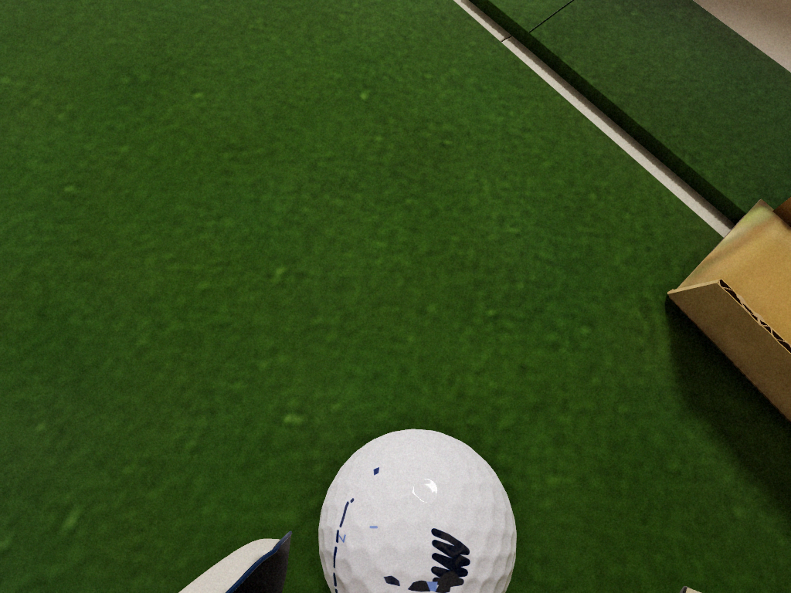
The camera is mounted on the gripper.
Q: Which of point (741, 486) and point (536, 448) is closer to the fingertips of the robot arm?
A: Point (536, 448).
Q: Is point (454, 40) less than 8 centimeters from the gripper's fingertips?
A: No.
